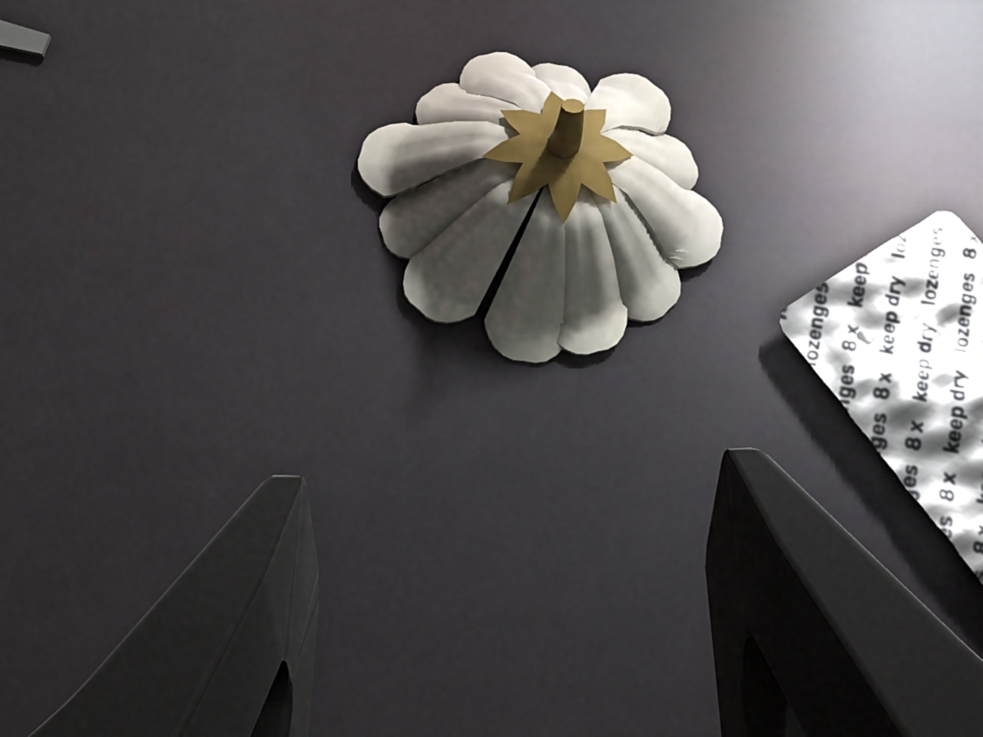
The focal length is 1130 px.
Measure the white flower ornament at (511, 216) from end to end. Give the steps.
Real size ≈ 5.5 cm
Edges: (408, 263), (681, 141)
Size in the image = sqrt((681 - 408)^2 + (263 - 141)^2) = 299 px
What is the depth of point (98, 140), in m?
0.210
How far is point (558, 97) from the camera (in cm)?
18.7
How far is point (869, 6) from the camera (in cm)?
22.0
